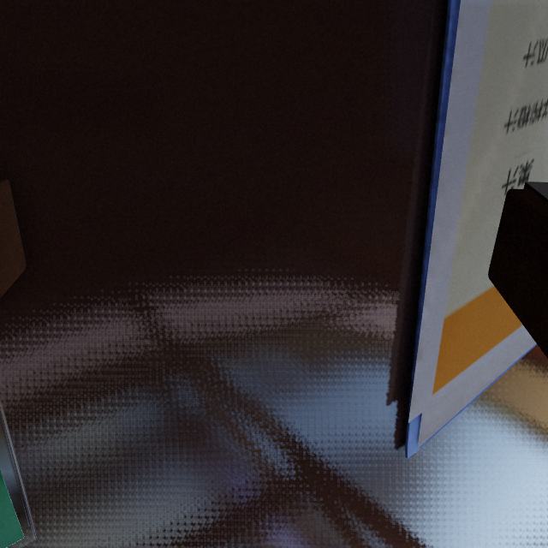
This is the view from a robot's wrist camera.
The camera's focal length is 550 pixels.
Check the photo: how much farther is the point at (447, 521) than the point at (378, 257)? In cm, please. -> 14.4
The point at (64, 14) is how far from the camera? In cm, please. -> 8.4
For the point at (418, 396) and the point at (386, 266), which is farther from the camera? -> point at (418, 396)
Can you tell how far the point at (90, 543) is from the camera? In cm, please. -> 13.1
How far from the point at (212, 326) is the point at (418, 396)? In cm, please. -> 10.8
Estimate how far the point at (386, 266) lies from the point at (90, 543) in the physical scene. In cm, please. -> 10.9
